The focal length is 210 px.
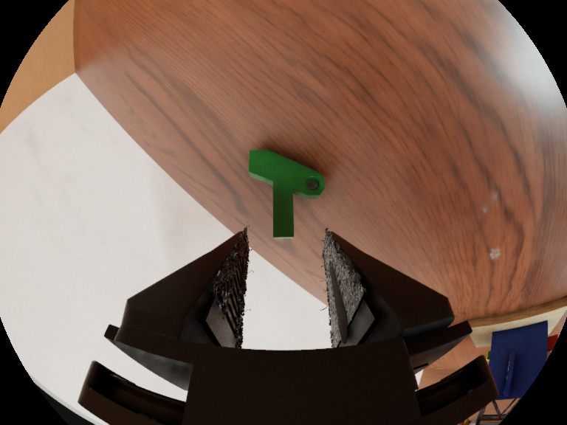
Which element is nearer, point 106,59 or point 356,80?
point 356,80

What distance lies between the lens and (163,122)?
0.18m

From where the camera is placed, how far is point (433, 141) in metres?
0.09

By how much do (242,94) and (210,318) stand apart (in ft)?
0.45

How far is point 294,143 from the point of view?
0.14 metres

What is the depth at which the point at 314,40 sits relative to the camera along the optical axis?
8.3 cm

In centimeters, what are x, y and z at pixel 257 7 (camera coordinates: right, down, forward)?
(-1.5, -11.5, 7.5)

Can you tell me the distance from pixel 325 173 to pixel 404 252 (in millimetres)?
112

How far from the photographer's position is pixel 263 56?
0.330 feet

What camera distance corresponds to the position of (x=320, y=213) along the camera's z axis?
0.19 m

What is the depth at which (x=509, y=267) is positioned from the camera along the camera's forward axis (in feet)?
0.37

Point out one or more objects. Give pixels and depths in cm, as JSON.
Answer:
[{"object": "green t-shaped block", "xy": [277, 170], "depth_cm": 14.9}]

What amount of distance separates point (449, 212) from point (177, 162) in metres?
0.29

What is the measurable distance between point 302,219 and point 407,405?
189mm

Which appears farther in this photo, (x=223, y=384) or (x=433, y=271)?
(x=433, y=271)

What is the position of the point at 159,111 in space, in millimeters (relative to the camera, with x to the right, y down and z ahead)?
(-131, -107, 174)

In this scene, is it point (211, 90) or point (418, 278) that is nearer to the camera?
point (211, 90)

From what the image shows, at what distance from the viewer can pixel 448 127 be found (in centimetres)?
8.3
